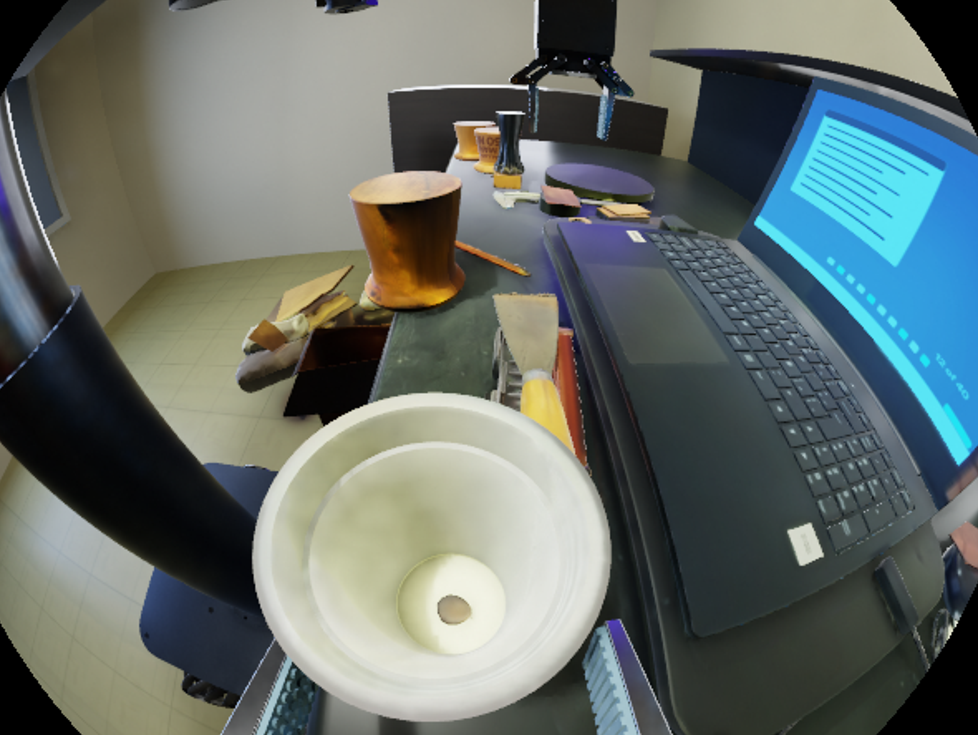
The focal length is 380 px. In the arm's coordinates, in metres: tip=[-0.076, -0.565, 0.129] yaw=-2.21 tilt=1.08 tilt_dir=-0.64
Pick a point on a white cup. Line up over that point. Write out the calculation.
White cup: pixel (450, 505)
Going straight down, the gripper lands at: (459, 633)
Error right in the picture ≈ -0.003 m
Error up in the picture ≈ 0.039 m
Picture right, in the arm's axes = (cos(yaw), sin(yaw)) = (cos(-2.21), sin(-2.21)) = (-0.597, -0.803)
Picture up, in the arm's axes = (-sin(yaw), cos(yaw)) = (0.803, -0.597)
Move = error right × picture right + error up × picture up = -0.003 × (-0.597, -0.803) + 0.039 × (0.803, -0.597) = (0.033, -0.021) m
New position = tip + move = (-0.076, -0.565) + (0.033, -0.021) = (-0.043, -0.586) m
Distance to move = √(0.033² + (-0.021)²) = 0.039 m
Lined up already (within 0.02 m)? 0.039 ≥ 0.02, so no
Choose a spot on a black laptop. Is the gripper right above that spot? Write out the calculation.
Black laptop: pixel (856, 312)
Going straight down, the gripper lands at: (459, 633)
Error right in the picture ≈ 0.329 m
Error up in the picture ≈ 0.161 m
Picture right, in the arm's axes = (cos(yaw), sin(yaw)) = (cos(-2.21), sin(-2.21)) = (-0.597, -0.803)
Picture up, in the arm's axes = (-sin(yaw), cos(yaw)) = (0.803, -0.597)
Move = error right × picture right + error up × picture up = 0.329 × (-0.597, -0.803) + 0.161 × (0.803, -0.597) = (-0.067, -0.360) m
New position = tip + move = (-0.076, -0.565) + (-0.067, -0.360) = (-0.143, -0.925) m
Distance to move = √((-0.067)² + (-0.360)²) = 0.366 m
Lined up (within 0.02 m)? 0.366 ≥ 0.02, so no
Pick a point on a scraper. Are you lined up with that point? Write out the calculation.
Scraper: pixel (522, 337)
Going straight down, the gripper lands at: (459, 633)
Error right in the picture ≈ 0.035 m
Error up in the picture ≈ 0.169 m
Picture right, in the arm's axes = (cos(yaw), sin(yaw)) = (cos(-2.21), sin(-2.21)) = (-0.597, -0.803)
Picture up, in the arm's axes = (-sin(yaw), cos(yaw)) = (0.803, -0.597)
Move = error right × picture right + error up × picture up = 0.035 × (-0.597, -0.803) + 0.169 × (0.803, -0.597) = (0.115, -0.129) m
New position = tip + move = (-0.076, -0.565) + (0.115, -0.129) = (0.039, -0.694) m
Distance to move = √(0.115² + (-0.129)²) = 0.173 m
Lined up (within 0.02 m)? 0.173 ≥ 0.02, so no
